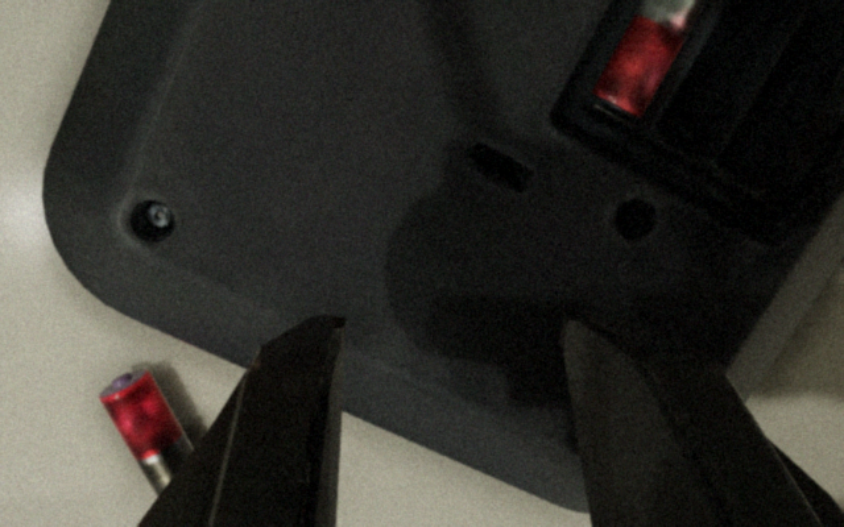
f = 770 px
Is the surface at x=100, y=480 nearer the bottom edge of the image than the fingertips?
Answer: Yes.
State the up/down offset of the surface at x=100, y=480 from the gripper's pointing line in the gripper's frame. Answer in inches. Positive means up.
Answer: -2.2
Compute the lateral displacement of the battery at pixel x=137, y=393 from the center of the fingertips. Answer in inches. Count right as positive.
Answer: -2.3
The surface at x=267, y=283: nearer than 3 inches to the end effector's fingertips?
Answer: Yes.
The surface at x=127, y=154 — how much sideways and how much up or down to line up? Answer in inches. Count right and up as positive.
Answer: (-2.0, 0.6)
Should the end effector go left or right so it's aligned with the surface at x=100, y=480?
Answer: left
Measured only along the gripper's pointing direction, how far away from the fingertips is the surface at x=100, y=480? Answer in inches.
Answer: 1.1
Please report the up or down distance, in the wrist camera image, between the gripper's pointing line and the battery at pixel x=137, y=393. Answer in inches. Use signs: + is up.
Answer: -1.2
